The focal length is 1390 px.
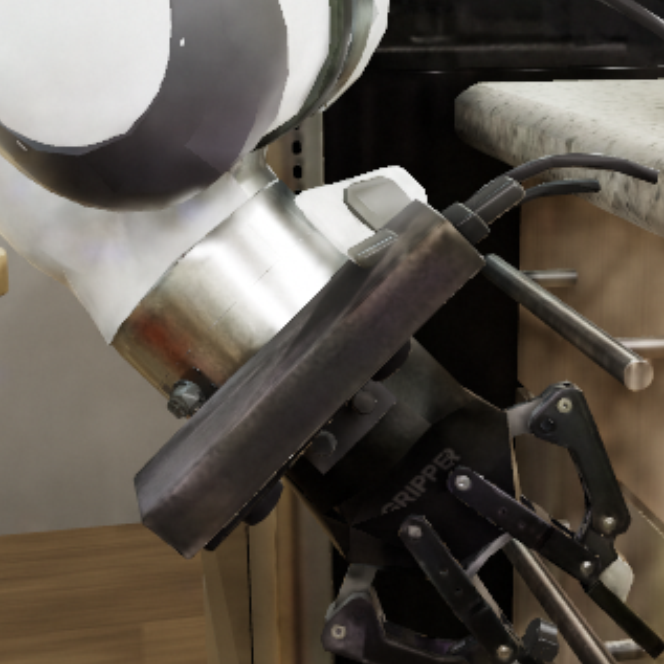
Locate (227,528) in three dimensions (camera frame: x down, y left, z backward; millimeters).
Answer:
(62, 33, -444)

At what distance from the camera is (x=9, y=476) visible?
7.810 ft

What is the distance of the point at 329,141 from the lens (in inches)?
28.30

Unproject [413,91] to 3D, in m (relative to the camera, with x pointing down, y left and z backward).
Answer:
(-0.125, -0.042, -0.719)

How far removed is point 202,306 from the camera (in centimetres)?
48.6

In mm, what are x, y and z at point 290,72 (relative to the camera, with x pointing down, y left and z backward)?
(-77, 12, -415)

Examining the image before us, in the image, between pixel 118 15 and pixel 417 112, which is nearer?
pixel 118 15

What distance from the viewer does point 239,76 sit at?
0.381 meters

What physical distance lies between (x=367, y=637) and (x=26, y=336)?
6.172 ft

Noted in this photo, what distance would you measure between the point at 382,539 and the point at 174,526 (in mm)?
110

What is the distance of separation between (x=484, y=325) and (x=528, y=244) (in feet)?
0.178

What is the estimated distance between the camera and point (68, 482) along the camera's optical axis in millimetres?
2399

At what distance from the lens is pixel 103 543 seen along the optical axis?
235.2cm

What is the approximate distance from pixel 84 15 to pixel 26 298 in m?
1.992

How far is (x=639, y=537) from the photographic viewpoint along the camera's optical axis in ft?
1.927

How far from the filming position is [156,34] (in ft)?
1.211

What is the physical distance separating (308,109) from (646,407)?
0.212m

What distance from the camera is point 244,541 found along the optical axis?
947 mm

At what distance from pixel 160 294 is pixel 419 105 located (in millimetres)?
276
